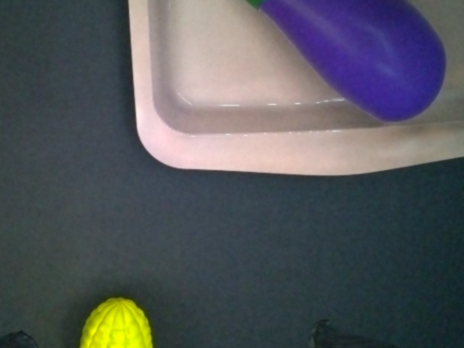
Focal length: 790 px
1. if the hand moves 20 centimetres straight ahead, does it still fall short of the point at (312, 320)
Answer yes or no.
No.
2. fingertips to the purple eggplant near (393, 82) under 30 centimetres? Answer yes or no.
Yes.
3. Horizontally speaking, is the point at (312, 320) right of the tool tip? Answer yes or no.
Yes.
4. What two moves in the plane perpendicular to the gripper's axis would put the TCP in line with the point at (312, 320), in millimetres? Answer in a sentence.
The in-plane displacement from the gripper axis to the point at (312, 320) amounts to 68 millimetres right and 94 millimetres down.
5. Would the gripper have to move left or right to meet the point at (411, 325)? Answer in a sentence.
To grasp the point at (411, 325), the jaws have to slide right.
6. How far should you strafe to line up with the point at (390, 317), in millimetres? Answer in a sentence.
The lateral move that lines the hand up with the point at (390, 317) is 101 millimetres right.
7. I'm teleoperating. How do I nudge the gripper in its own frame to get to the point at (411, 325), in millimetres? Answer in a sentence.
Measured from the fingertips in gripper coordinates, the point at (411, 325) lies 110 millimetres right, 98 millimetres down and 146 millimetres forward.
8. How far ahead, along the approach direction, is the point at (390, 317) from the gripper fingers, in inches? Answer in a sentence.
Along the tool axis, the point at (390, 317) sits beyond the tool tip by 5.7 inches.
